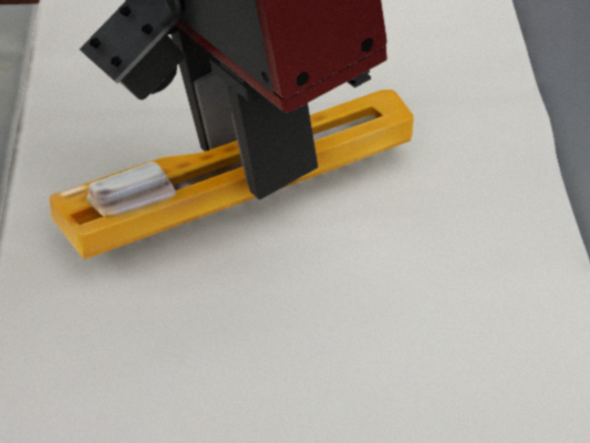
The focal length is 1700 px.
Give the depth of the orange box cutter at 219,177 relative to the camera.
662 millimeters

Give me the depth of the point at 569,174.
717 millimeters

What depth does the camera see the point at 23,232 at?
677 millimeters

